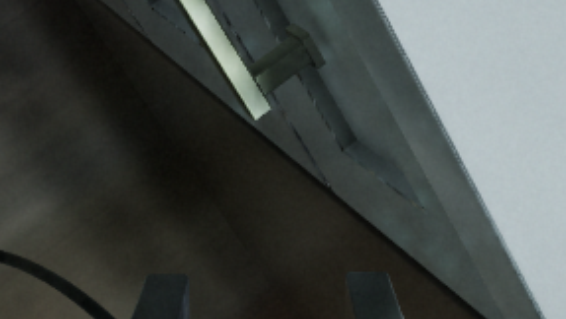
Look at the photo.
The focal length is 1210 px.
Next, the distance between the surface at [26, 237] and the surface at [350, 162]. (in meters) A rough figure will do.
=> My estimate is 0.81 m.
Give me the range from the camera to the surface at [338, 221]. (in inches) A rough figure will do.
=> Its depth is about 23 in.
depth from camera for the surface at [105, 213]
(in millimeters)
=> Close to 1257 mm.
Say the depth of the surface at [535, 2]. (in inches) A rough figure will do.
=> Looks like 10 in.
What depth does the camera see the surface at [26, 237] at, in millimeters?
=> I'd say 1231 mm.
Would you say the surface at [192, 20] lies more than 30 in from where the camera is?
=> nope
